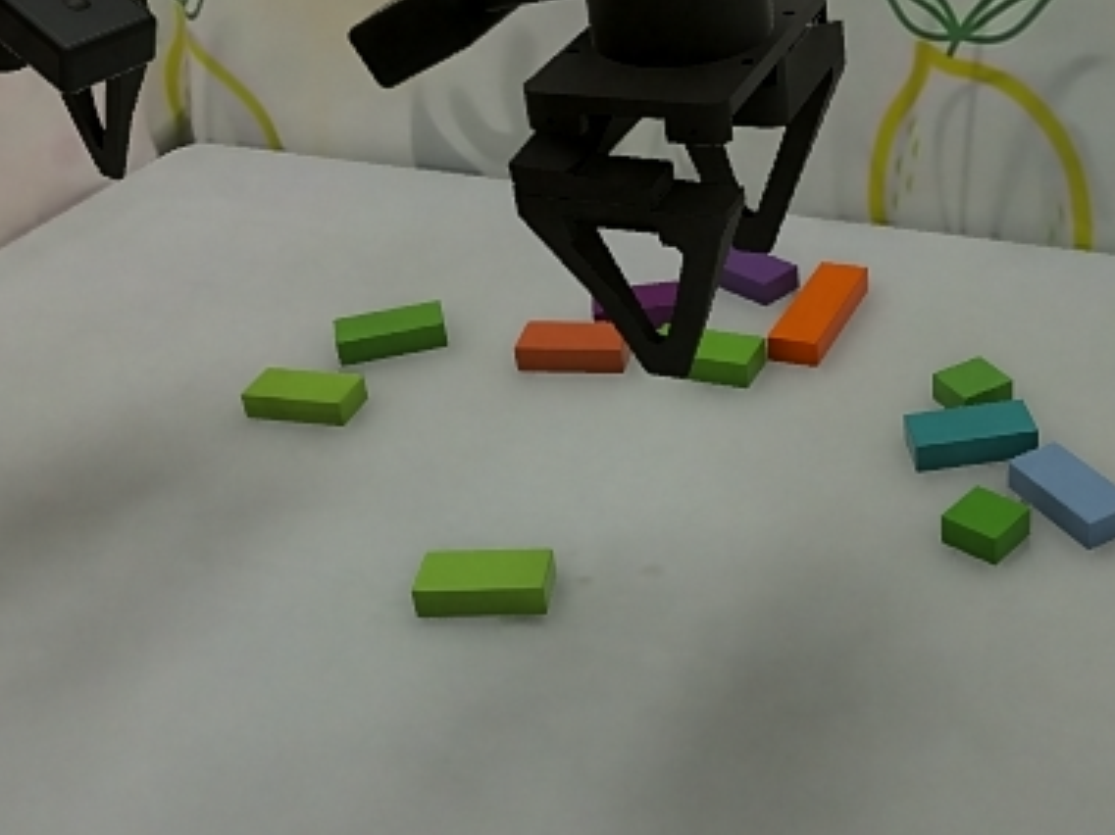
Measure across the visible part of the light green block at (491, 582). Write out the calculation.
True span ≈ 5.8 cm
Opposite edges: (415, 585), (555, 581)
Span in the image = √((555 − 415)² + (585 − 581)²) = 140 px
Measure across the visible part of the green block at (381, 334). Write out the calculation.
True span ≈ 5.7 cm
Opposite edges: (335, 343), (443, 323)
Span in the image = √((443 − 335)² + (343 − 323)²) = 110 px
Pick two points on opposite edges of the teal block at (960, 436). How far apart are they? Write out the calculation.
True span ≈ 6.2 cm
Opposite edges: (906, 444), (1038, 426)
Span in the image = √((1038 − 906)² + (444 − 426)²) = 133 px
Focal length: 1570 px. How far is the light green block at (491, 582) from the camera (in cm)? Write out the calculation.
Distance = focal length × true span / span in the image = 1570 × 5.8 / 140 = 65.0 cm
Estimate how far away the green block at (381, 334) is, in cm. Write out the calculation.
Distance = focal length × true span / span in the image = 1570 × 5.7 / 110 = 81.4 cm
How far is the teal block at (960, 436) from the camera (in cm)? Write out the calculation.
Distance = focal length × true span / span in the image = 1570 × 6.2 / 133 = 73.2 cm
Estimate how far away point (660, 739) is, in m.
0.592
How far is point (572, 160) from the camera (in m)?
0.461
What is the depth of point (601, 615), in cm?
65.6
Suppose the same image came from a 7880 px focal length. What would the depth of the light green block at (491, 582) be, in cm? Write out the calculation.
Distance = focal length × true span / span in the image = 7880 × 5.8 / 140 = 326.5 cm
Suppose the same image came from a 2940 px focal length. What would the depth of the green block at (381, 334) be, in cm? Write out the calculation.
Distance = focal length × true span / span in the image = 2940 × 5.7 / 110 = 152.3 cm
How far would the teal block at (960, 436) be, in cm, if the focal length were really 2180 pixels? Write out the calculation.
Distance = focal length × true span / span in the image = 2180 × 6.2 / 133 = 101.6 cm
